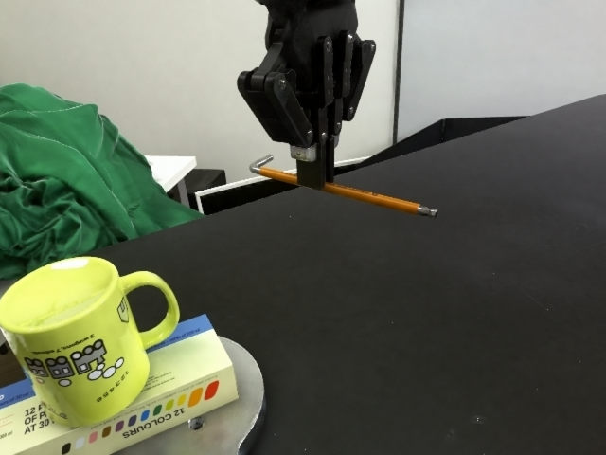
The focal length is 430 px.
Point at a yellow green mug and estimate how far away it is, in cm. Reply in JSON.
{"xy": [94, 331], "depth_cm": 28.3}
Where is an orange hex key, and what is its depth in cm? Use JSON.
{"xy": [341, 190], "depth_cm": 31.0}
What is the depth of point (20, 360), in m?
0.289
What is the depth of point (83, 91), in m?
1.787
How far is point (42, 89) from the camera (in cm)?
83.9
